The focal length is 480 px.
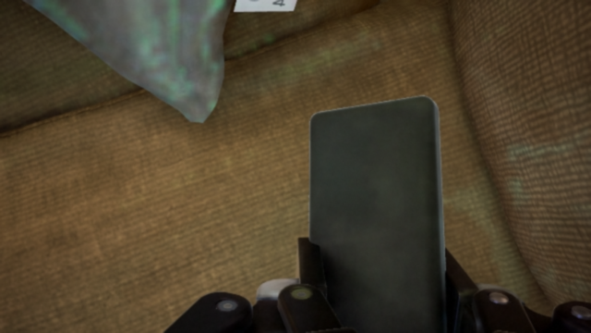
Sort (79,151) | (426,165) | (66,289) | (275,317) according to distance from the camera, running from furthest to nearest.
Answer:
(79,151), (66,289), (426,165), (275,317)

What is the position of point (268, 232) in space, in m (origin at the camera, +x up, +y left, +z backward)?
(-0.041, 0.017, -0.294)

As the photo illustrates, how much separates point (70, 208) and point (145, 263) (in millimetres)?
57

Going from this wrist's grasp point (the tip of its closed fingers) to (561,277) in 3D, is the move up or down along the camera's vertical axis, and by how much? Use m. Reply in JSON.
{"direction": "down", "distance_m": 0.023}

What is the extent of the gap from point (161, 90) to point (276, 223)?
0.105 meters

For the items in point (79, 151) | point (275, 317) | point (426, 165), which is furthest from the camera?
point (79, 151)

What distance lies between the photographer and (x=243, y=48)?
0.319 meters

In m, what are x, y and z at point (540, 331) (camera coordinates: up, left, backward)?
(-0.041, -0.061, -0.118)

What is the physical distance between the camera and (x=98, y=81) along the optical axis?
0.311m

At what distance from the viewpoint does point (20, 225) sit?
0.935 ft

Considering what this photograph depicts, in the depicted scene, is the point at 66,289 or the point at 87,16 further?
the point at 66,289

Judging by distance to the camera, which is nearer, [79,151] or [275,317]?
[275,317]

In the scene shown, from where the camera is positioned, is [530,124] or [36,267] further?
[36,267]

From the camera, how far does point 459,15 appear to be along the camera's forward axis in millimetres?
293

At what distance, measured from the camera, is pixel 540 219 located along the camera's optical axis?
9.62 inches

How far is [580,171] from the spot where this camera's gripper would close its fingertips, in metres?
0.109

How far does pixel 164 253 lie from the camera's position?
0.286m

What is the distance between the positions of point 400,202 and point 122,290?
0.661ft

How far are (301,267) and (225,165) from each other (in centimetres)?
16.5

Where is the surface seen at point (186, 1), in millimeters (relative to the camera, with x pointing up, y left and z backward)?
(74, 48, -213)

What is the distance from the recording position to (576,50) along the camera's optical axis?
19.7cm

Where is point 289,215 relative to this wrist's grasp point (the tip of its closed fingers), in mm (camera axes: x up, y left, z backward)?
(4, 29, -126)

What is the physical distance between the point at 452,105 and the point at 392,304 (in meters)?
0.185

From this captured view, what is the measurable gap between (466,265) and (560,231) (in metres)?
0.070

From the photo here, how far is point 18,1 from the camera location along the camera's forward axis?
0.972 ft

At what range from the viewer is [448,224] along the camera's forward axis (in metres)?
0.291

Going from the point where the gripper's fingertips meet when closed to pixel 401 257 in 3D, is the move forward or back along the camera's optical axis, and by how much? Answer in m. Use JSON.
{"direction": "back", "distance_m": 0.028}
